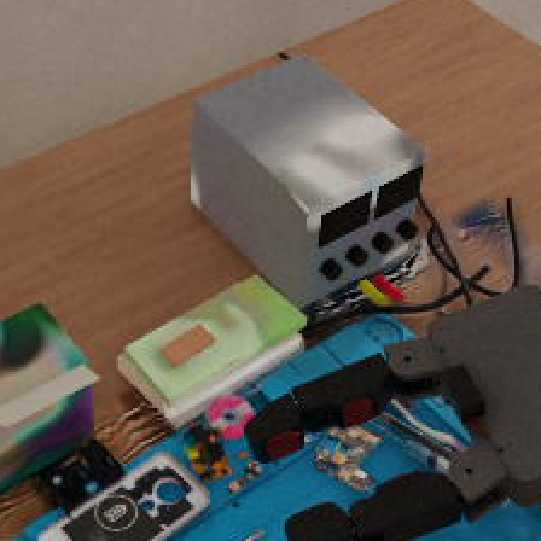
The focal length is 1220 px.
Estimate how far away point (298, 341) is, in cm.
124.5
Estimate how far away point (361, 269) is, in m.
1.32
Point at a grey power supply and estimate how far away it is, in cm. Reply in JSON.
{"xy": [266, 153], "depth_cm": 125.7}
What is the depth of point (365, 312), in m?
1.28
